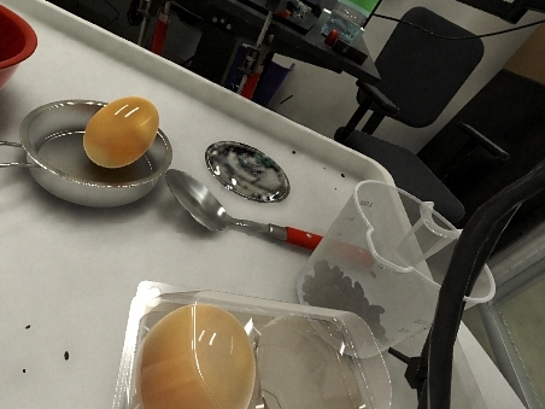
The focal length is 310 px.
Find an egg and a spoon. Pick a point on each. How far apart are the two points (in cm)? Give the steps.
Egg: pixel (116, 145), depth ≈ 21.8 cm
Spoon: pixel (205, 210), depth ≈ 24.3 cm
Offset in the image plane ≈ 7.7 cm
Depth offset = 24.3 − 21.8 = 2.5 cm
Straight-line distance = √(offset in the image plane² + depth offset²) = √(7.7² + 2.5²) = 8.1 cm
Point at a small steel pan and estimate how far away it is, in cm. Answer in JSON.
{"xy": [63, 130], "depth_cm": 25.0}
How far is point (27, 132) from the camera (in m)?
0.200
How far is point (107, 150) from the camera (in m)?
0.217
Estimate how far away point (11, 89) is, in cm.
27.1
